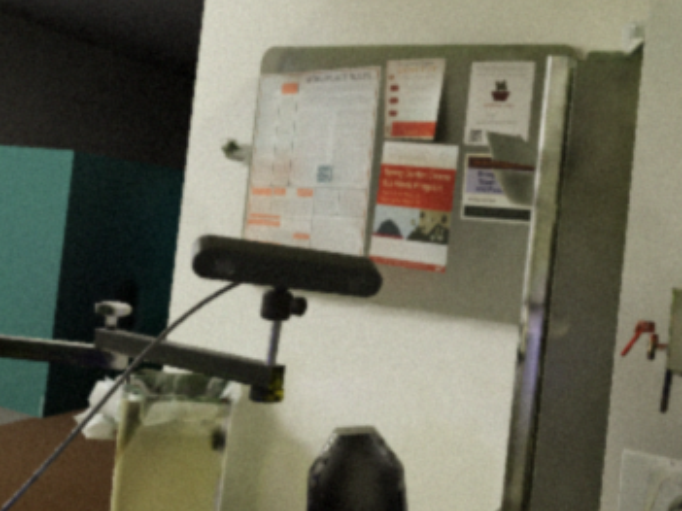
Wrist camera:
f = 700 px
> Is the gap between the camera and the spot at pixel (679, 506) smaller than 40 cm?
no
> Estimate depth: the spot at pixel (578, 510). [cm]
124.5 cm
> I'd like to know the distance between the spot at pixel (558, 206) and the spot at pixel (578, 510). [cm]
55.2 cm
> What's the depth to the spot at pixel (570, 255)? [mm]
1253 mm
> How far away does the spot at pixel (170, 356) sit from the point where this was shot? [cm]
73.1 cm
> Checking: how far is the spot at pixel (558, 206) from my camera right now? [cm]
127.6 cm
